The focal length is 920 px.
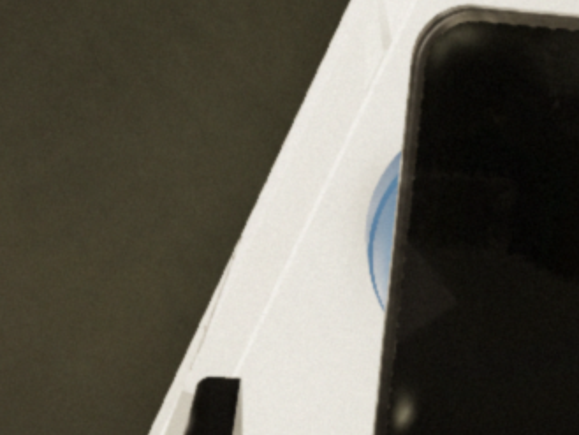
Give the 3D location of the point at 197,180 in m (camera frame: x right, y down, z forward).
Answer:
(-0.088, -0.037, 0.908)

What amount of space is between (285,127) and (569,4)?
2.131 ft

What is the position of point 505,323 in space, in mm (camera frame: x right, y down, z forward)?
(40, 20, 170)

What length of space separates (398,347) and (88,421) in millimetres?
885

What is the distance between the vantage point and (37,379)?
3.261ft

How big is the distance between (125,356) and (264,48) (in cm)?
35.4

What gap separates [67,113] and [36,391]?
303 mm

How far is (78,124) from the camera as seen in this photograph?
899 millimetres

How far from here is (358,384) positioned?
0.281 metres

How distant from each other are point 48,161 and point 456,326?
2.599 ft

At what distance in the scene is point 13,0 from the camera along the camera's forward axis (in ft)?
2.838

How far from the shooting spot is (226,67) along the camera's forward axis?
0.869 meters

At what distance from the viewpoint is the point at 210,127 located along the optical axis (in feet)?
2.919

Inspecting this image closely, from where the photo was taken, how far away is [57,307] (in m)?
0.965

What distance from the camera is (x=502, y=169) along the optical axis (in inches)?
6.31

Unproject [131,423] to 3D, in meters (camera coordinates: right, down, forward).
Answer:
(-0.165, 0.216, 1.003)

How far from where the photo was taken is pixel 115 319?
965 mm

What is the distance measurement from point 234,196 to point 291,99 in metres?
0.113
